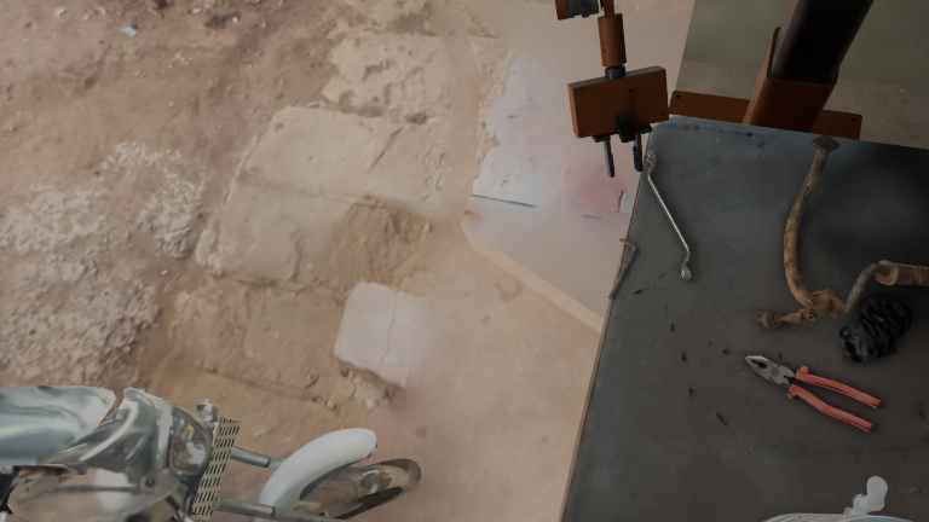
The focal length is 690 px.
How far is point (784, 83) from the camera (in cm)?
148.9
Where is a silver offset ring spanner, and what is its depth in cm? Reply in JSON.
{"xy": [651, 160], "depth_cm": 132.4}
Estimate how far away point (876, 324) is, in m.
1.14
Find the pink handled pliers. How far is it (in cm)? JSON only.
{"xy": [762, 366], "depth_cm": 117.2}
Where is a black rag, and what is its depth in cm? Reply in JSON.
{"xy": [875, 312], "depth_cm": 115.1}
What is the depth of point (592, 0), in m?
1.10
